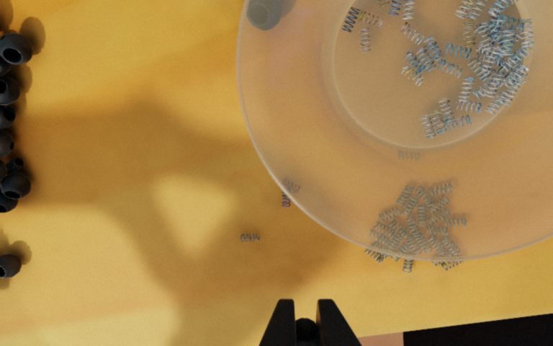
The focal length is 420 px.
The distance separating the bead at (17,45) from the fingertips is 23.0 cm.
